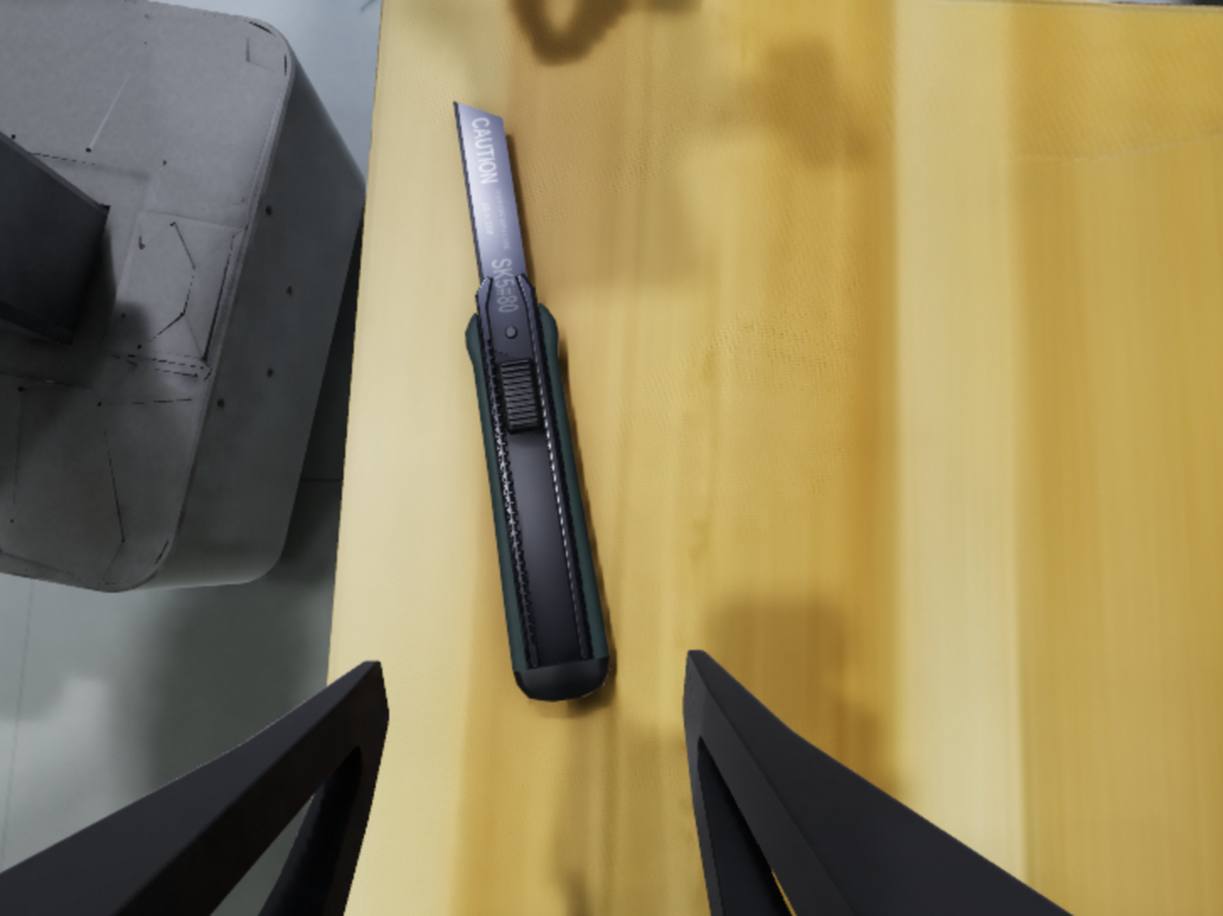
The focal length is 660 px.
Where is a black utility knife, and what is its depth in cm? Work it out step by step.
Pixel: (571, 632)
Edges: (473, 107), (567, 700)
Size in pixels = √((567 − 473)² + (700 − 107)²) = 600 px
Actual size ≈ 22.4 cm
Distance from the camera = focal length × actual size / size in pixels = 660 × 22.4 / 600 = 24.6 cm
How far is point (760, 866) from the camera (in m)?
0.094
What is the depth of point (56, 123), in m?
0.554
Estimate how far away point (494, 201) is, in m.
0.249
